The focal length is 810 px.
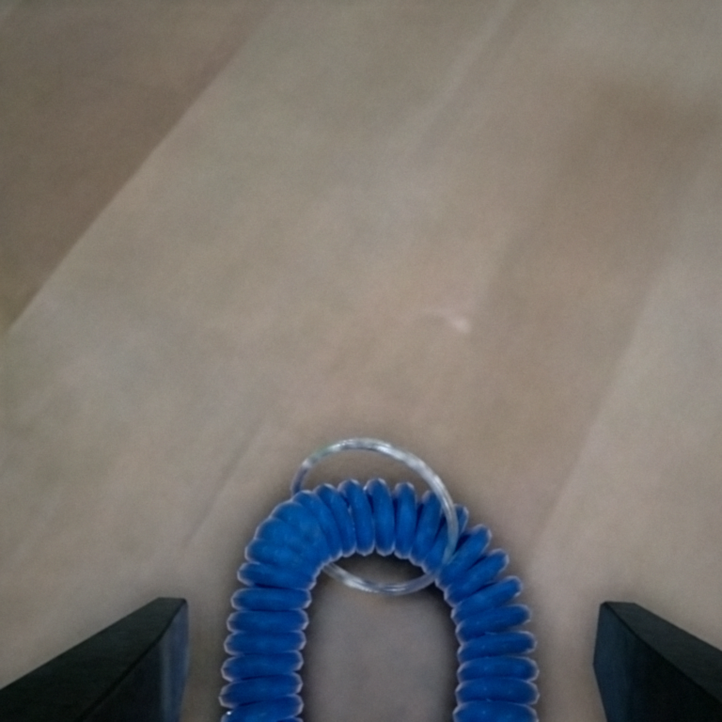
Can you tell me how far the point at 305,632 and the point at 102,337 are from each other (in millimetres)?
59

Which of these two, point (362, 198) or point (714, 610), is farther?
point (362, 198)

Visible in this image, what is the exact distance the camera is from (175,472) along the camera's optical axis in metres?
0.13

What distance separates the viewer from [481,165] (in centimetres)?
15.4

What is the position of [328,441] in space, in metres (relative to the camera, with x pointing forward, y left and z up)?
(0.129, 0.005, -0.013)

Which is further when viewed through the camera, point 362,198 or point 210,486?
point 362,198

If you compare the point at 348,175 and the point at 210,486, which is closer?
the point at 210,486

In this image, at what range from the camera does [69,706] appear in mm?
71

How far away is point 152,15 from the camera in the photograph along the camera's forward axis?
0.17m

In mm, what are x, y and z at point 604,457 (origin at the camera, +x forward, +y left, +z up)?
(128, -39, -15)

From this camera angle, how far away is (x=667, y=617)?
4.62 inches

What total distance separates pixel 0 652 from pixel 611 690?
0.08 metres

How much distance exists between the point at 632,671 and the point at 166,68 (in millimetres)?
139

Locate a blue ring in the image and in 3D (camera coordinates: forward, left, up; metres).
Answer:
(292, 525), at (0.109, 0.009, -0.022)

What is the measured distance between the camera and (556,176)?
15.4cm

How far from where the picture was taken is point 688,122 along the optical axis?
160 millimetres

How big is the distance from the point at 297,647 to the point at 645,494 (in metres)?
0.06

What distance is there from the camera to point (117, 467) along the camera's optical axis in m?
0.13
